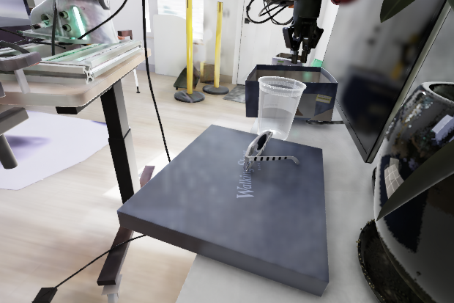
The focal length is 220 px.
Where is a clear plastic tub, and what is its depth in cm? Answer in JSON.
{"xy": [274, 95], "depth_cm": 50.6}
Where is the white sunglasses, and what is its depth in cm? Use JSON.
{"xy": [258, 141], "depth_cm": 44.6}
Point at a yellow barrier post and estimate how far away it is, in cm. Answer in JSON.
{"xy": [189, 21], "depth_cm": 224.3}
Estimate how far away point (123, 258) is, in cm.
79.2
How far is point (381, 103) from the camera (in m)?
0.449
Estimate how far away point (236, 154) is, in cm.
44.4
